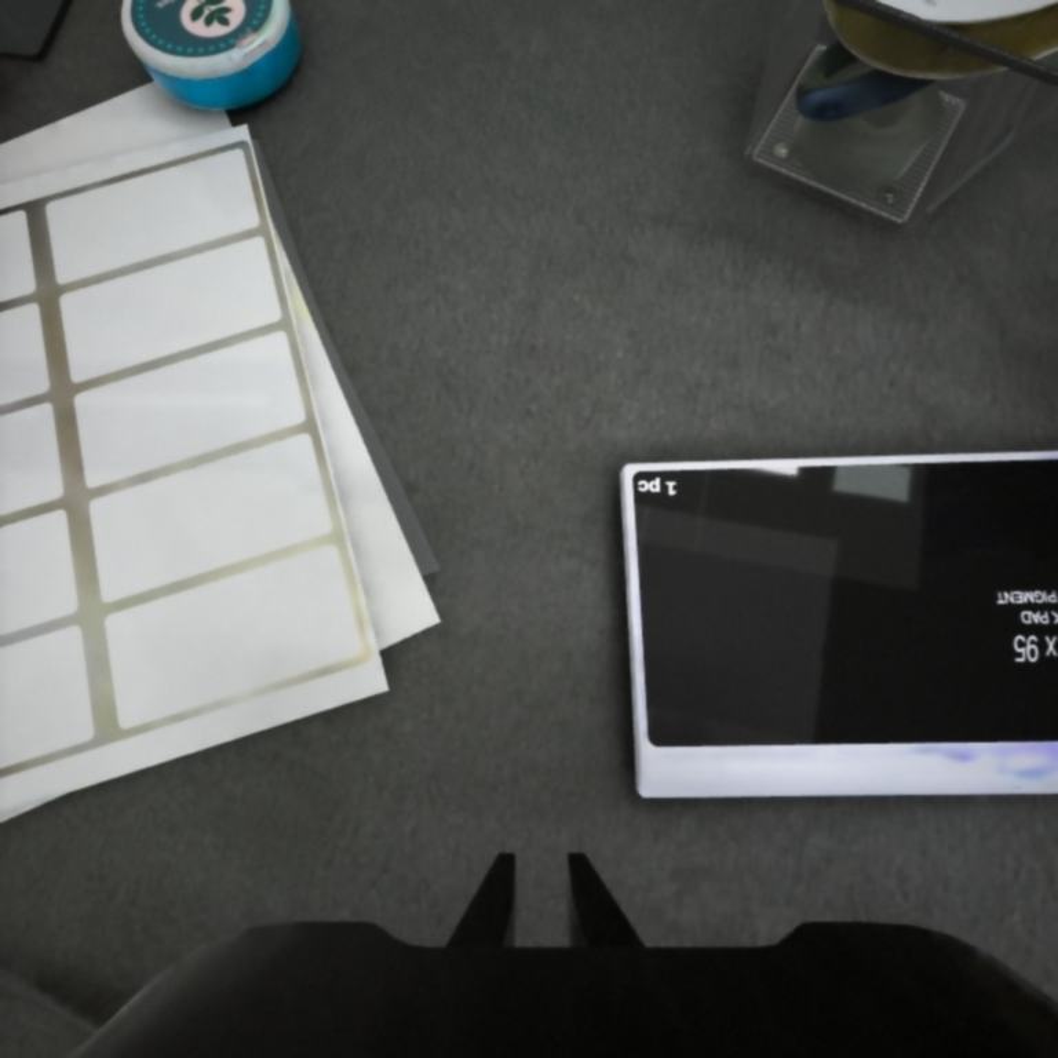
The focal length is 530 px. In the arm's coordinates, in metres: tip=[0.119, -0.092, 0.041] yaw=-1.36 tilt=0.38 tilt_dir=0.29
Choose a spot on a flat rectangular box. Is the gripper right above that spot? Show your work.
Flat rectangular box: pixel (831, 668)
Going straight down, the gripper lands at: (543, 779)
Gap right in the picture ≈ 0.102 m
Gap up in the picture ≈ 0.042 m
Picture right, in the arm's axes = (cos(yaw), sin(yaw)) = (cos(-1.36), sin(-1.36)) = (0.209, -0.978)
Picture up, in the arm's axes = (-sin(yaw), cos(yaw)) = (0.978, 0.209)
Move = gap right * picture right + gap up * picture up = 0.102 * (0.209, -0.978) + 0.042 * (0.978, 0.209) = (0.062, -0.091) m
Target = tip + move = (0.119, -0.092) + (0.062, -0.091) = (0.181, -0.183) m
Distance to move = sqrt(0.062^2 + (-0.091)^2) = 0.110 m
Lined up (within 0.02 m)? 0.110 >= 0.02, so no
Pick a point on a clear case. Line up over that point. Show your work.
Clear case: pixel (834, 110)
Going straight down, the gripper lands at: (543, 779)
Gap right in the picture ≈ 0.114 m
Gap up in the picture ≈ 0.250 m
Picture right, in the arm's axes = (cos(yaw), sin(yaw)) = (cos(-1.36), sin(-1.36)) = (0.209, -0.978)
Picture up, in the arm's axes = (-sin(yaw), cos(yaw)) = (0.978, 0.209)
Move = gap right * picture right + gap up * picture up = 0.114 * (0.209, -0.978) + 0.250 * (0.978, 0.209) = (0.268, -0.059) m
Target = tip + move = (0.119, -0.092) + (0.268, -0.059) = (0.387, -0.151) m
Distance to move = sqrt(0.268^2 + (-0.059)^2) = 0.274 m
Already lined up (within 0.02 m)? 0.274 >= 0.02, so no
